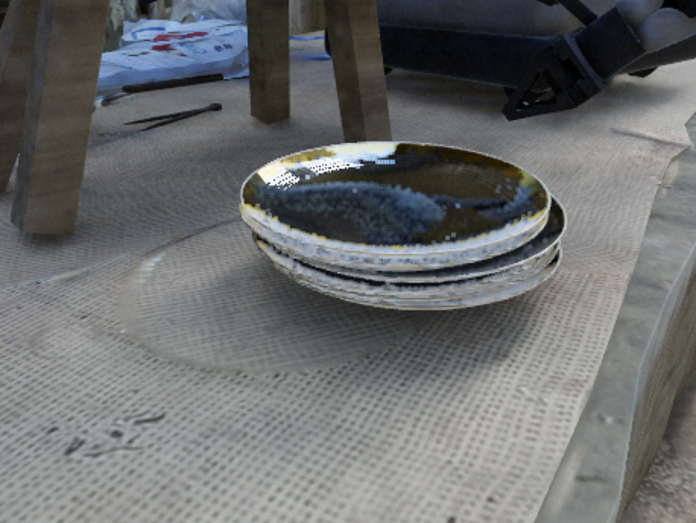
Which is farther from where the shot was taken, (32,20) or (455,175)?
(32,20)

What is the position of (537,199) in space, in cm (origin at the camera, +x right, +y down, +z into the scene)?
(12.5, -4.1, 41.1)

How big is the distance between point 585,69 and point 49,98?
48.6 centimetres

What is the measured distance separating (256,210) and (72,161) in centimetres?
19.7

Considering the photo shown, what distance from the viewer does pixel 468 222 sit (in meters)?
0.418

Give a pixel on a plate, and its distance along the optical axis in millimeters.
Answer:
(301, 207), 438 millimeters

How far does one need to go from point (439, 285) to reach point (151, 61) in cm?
96.4

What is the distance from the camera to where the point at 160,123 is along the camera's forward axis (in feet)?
2.815

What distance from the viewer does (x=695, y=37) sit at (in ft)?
3.386

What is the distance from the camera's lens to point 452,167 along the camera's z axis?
48.8 cm

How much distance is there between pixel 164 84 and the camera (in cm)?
111.1

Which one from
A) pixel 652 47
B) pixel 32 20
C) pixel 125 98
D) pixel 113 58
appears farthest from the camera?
pixel 113 58

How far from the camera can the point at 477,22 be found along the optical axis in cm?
87.6

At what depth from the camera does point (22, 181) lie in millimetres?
489

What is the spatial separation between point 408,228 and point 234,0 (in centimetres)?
129.2

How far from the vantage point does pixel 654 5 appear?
0.589 metres

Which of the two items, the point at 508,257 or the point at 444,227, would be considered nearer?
the point at 508,257

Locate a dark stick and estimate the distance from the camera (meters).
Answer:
(178, 82), 1.128 meters

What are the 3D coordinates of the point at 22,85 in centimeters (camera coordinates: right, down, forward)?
(-31.5, -17.0, 57.0)
